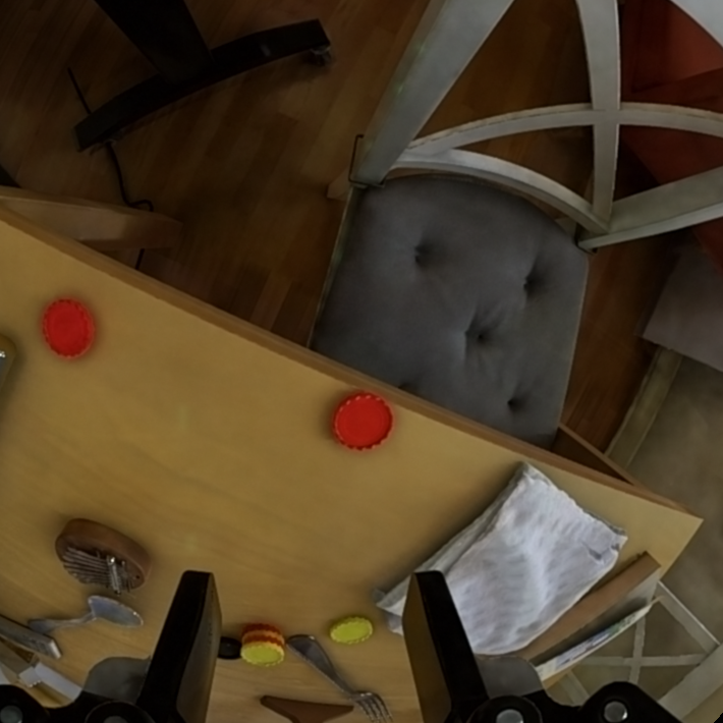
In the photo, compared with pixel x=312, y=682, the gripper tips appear higher.
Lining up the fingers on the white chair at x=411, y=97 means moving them 75 millimeters right and 200 millimeters up.
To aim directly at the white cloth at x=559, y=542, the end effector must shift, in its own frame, down.
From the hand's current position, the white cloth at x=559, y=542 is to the right.
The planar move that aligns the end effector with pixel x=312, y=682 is 3 millimeters right and 301 millimeters down.
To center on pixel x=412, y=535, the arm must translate right.
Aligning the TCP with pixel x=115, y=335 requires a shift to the left.
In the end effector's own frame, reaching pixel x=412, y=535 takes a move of 67 millimeters right, 94 millimeters down and 130 millimeters forward.
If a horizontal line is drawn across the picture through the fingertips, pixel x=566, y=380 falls above it.
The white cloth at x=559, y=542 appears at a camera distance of 204 millimeters.
